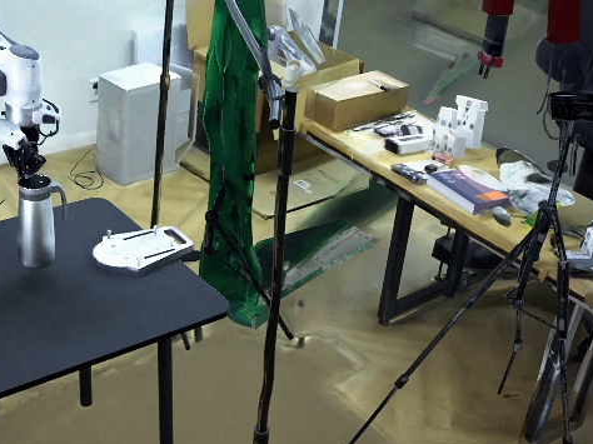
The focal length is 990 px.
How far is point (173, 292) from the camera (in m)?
2.59
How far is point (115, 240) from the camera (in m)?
2.74
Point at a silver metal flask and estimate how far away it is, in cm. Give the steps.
Pixel: (40, 230)
Opposite edges: (42, 174), (42, 267)
Size in pixels = 267 − 174 = 93 px
True size ≈ 24.0 cm
Distance from the camera = focal length × true size ÷ size in pixels = 990 × 24.0 ÷ 93 = 255.5 cm
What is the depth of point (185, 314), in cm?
250.6
